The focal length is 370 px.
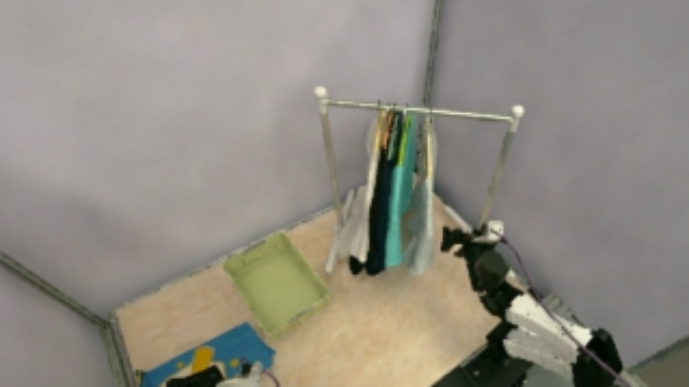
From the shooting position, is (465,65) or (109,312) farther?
(109,312)

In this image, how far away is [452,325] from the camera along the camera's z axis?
3.471ft

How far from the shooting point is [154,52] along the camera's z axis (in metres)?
0.88

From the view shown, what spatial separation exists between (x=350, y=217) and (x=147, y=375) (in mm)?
752

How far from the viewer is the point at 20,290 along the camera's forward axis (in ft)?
3.27

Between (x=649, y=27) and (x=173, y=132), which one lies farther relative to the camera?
(x=173, y=132)

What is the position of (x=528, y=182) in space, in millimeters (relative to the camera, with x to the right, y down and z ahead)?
(568, -33, 1036)

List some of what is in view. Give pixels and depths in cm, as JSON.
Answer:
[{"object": "green plastic basket", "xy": [277, 290], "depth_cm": 119.9}]

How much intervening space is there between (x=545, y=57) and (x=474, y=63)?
9.83 inches

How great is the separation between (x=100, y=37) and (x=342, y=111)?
0.59 meters

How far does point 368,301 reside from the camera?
1.14 m

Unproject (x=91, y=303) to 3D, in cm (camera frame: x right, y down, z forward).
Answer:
(-72.0, 33.5, 120.0)

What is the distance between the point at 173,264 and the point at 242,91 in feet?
2.02

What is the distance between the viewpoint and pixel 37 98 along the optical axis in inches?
32.83

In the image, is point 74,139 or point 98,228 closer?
point 74,139

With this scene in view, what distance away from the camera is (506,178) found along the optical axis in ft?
3.65

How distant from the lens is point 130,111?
92.4 centimetres

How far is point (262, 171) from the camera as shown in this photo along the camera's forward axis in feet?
3.94
